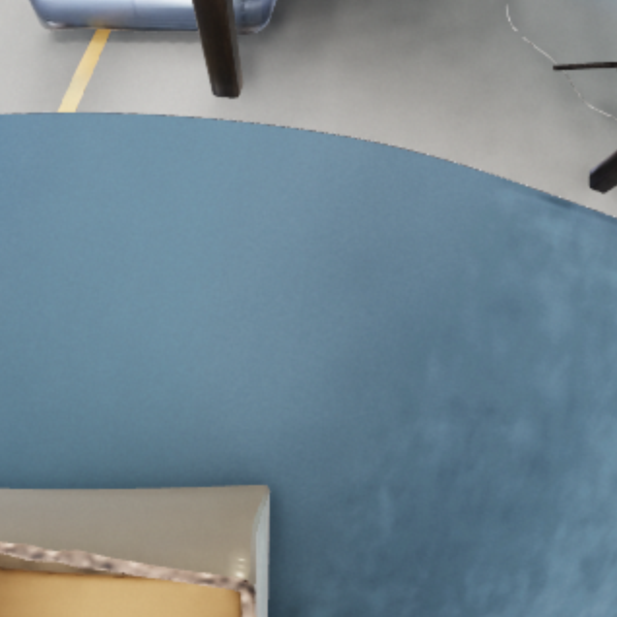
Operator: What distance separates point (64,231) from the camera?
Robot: 29.7 centimetres
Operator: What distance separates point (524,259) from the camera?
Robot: 31.0 centimetres
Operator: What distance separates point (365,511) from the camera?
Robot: 27.6 centimetres
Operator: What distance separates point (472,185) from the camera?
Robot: 31.7 centimetres
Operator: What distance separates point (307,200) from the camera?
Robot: 30.8 centimetres
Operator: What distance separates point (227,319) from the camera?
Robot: 29.2 centimetres
